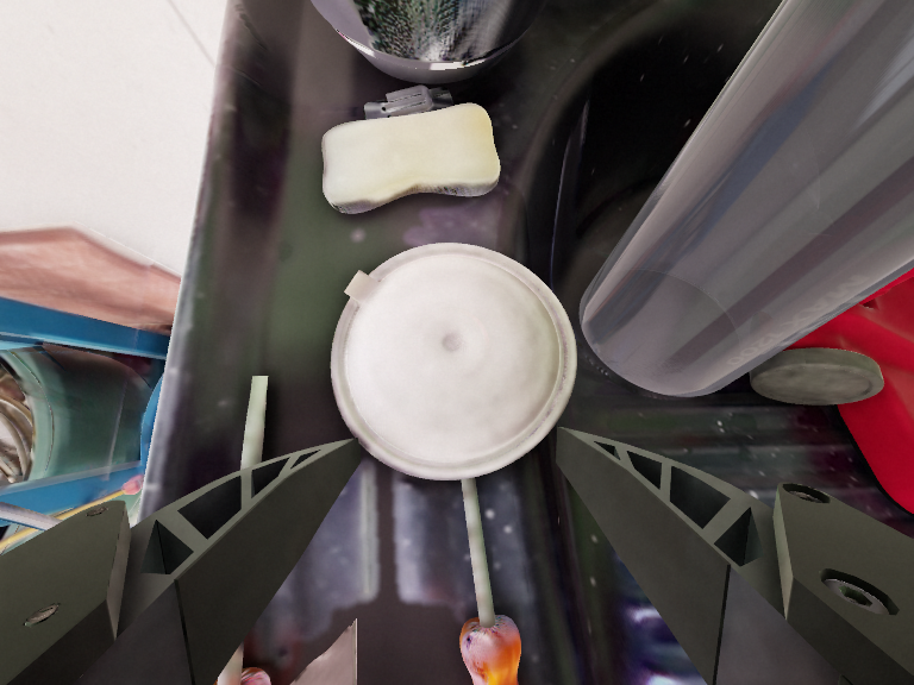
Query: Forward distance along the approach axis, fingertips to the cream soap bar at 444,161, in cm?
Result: Roughly 4.3 centimetres.
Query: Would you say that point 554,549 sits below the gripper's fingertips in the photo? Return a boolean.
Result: True.
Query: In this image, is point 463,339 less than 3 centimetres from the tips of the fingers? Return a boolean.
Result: False
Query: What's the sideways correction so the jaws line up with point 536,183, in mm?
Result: Should be 44 millimetres to the right.
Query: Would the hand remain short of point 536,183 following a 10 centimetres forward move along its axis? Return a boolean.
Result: False
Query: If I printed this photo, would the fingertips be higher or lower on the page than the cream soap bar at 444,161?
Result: In the photo, the fingertips appear lower than the cream soap bar at 444,161.
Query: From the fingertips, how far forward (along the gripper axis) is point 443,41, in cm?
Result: About 3.2 centimetres, forward only.
